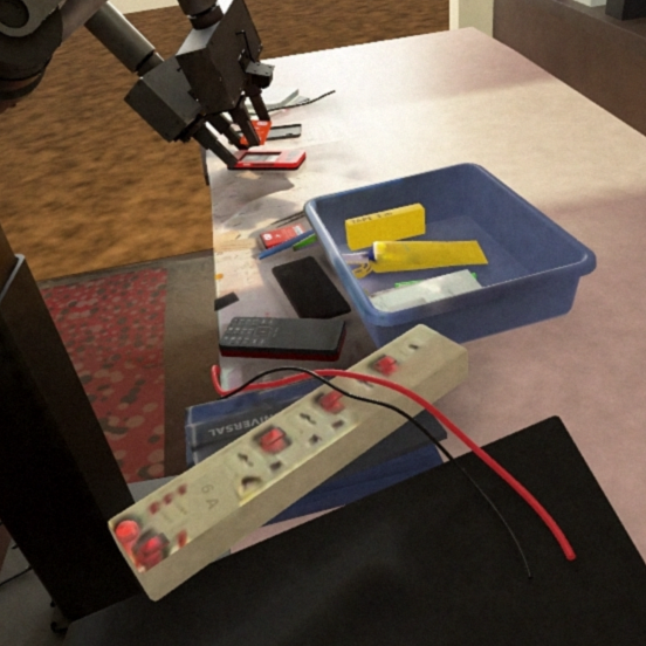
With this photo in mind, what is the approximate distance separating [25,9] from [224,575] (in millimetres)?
412

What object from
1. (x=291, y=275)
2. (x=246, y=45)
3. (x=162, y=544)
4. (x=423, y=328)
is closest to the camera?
(x=162, y=544)

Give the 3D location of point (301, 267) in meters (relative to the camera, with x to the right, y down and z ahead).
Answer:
(-0.023, -0.060, 0.698)

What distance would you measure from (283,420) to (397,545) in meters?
0.110

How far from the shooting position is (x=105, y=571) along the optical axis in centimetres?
116.3

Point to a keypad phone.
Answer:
(299, 331)

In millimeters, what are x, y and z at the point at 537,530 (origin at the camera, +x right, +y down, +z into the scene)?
(126, 121, 383)

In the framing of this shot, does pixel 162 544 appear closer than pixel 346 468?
Yes

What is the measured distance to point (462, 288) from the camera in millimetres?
601

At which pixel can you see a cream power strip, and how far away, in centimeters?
[291, 448], 41.7 centimeters

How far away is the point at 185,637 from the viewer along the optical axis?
35.6 centimetres

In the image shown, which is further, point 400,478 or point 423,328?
point 423,328

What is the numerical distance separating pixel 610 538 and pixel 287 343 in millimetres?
306

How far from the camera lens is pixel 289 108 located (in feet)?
3.762

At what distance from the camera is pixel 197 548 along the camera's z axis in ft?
1.233

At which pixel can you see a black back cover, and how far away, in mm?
[323, 301], 641 mm

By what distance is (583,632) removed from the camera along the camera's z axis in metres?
0.334

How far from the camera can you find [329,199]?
70.9 cm

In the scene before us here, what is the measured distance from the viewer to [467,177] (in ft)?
2.406

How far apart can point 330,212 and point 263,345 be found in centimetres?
20.4
